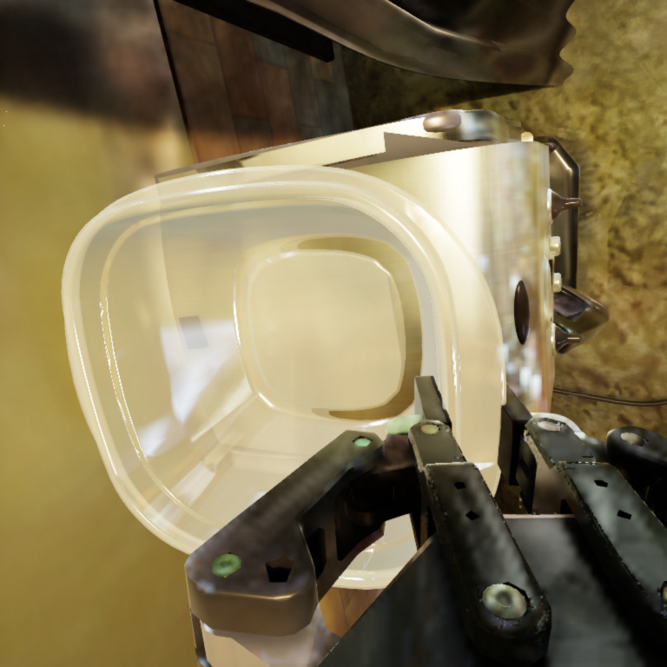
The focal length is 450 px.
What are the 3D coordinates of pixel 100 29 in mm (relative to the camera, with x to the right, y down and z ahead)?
(-141, -184, 273)

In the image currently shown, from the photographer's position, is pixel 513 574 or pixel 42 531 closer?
pixel 513 574

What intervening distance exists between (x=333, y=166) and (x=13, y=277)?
6.70 inches

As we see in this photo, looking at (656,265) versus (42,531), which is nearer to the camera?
(42,531)

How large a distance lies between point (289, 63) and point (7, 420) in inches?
15.51

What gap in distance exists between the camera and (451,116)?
0.209m

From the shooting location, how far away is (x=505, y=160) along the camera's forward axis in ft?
0.641

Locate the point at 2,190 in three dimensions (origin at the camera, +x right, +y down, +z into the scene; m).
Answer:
(-0.165, -0.071, 0.224)

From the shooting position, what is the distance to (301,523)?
0.090 meters

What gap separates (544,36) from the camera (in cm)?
44.0

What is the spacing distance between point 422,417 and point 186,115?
293mm

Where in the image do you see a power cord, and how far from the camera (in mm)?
(639,404), 503 mm

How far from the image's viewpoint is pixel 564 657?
0.063 meters

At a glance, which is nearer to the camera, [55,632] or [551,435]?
[551,435]

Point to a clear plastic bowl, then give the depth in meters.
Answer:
(185,377), 0.228 meters

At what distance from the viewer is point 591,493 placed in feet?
0.284

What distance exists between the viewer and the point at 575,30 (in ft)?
1.414

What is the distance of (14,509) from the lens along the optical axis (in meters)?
0.223

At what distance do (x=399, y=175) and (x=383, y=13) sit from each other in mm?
217
